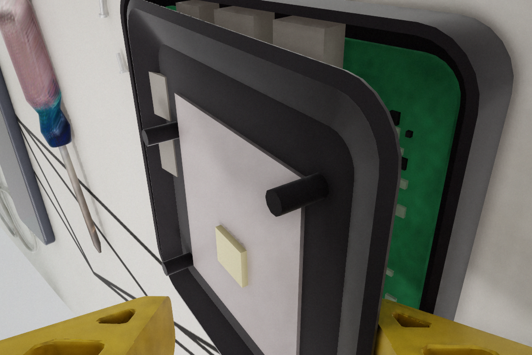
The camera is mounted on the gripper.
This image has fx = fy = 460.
The lateral correction needed for the pink handled screwdriver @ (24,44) is to the left.
To grasp the phone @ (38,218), the jaws have to slide left.
According to the wrist camera, the pink handled screwdriver sits relative to the claw's center line at 1.8cm up.
Relative to the camera, the phone sits at a depth of 37.9cm.
